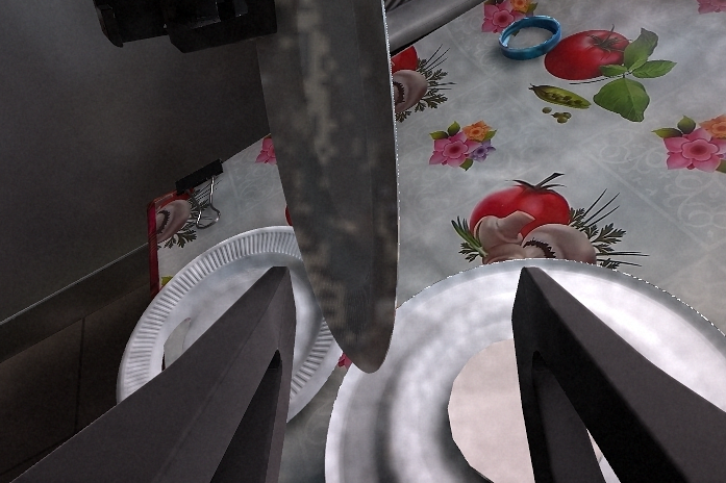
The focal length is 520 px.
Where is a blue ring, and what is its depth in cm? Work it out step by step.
Position in the image: (545, 23)
Opposite edges: (499, 45), (560, 30)
Span in pixels = √((560 - 499)² + (45 - 30)²) = 63 px
Physical span ≈ 5.5 cm
Depth = focal length × physical span / span in pixels = 520 × 5.5 / 63 = 45.4 cm
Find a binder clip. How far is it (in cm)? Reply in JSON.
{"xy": [218, 168], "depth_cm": 52.6}
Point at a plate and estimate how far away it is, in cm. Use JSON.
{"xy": [344, 106], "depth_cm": 15.2}
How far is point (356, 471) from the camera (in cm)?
22.7
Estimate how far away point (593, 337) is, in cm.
6.8
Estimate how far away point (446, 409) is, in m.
0.23
